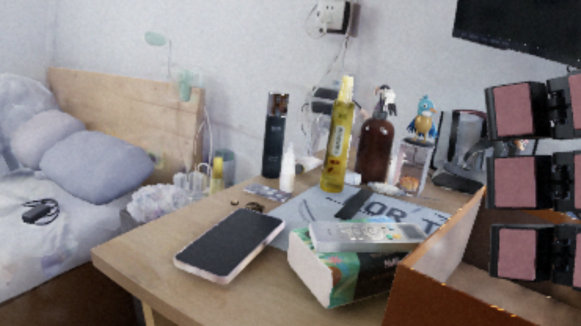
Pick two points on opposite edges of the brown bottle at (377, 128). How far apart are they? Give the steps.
Physical size ≈ 20.2 cm
Edges: (368, 183), (384, 88)
Size in pixels = √((384 - 368)² + (183 - 88)²) = 96 px
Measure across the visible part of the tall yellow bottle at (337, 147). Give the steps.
Physical size ≈ 16.8 cm
Edges: (330, 192), (345, 102)
Size in pixels = √((345 - 330)² + (192 - 102)²) = 91 px
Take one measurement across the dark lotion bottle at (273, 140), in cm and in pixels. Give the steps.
Physical size ≈ 12.0 cm
Edges: (270, 178), (276, 117)
Size in pixels = √((276 - 270)² + (178 - 117)²) = 61 px
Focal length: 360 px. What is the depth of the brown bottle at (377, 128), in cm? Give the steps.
Depth = focal length · physical size / size in pixels = 360 · 20.2 / 96 = 75.8 cm
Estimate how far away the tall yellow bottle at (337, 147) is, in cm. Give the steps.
Depth = focal length · physical size / size in pixels = 360 · 16.8 / 91 = 66.5 cm
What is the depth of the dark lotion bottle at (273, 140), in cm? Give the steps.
Depth = focal length · physical size / size in pixels = 360 · 12.0 / 61 = 70.8 cm
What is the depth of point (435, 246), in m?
0.320
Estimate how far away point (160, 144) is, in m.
1.319
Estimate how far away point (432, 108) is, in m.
0.689
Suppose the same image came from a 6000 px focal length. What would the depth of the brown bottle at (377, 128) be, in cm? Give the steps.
Depth = focal length · physical size / size in pixels = 6000 · 20.2 / 96 = 1262.5 cm
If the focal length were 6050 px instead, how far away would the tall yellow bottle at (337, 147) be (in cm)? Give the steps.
Depth = focal length · physical size / size in pixels = 6050 · 16.8 / 91 = 1116.9 cm
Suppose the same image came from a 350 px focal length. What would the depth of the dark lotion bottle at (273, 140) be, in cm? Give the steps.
Depth = focal length · physical size / size in pixels = 350 · 12.0 / 61 = 68.9 cm
